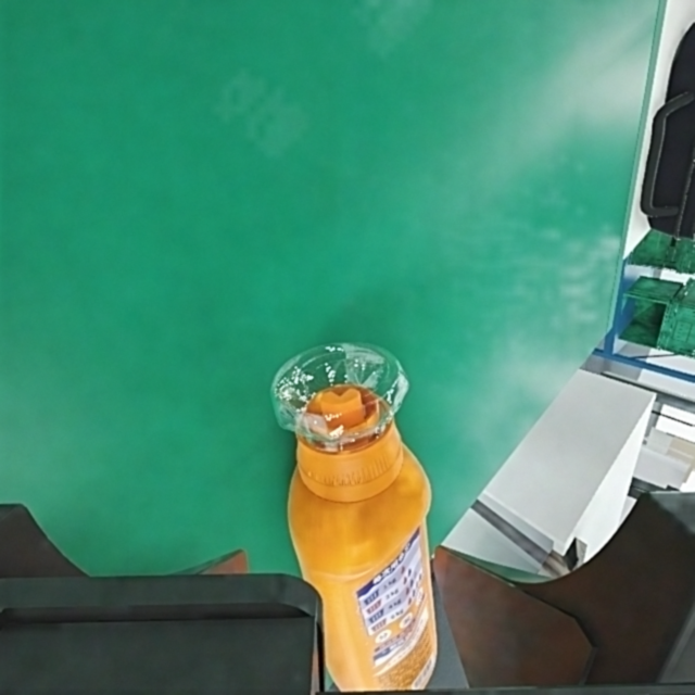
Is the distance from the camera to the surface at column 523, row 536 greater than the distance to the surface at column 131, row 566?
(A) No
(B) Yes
B

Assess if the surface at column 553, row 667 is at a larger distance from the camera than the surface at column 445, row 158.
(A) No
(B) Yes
A

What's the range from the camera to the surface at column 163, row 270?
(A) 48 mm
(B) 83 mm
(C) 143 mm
C

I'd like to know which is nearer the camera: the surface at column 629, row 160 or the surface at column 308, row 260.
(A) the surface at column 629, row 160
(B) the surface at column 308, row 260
B

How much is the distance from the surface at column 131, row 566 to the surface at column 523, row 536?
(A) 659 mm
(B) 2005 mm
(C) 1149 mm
C

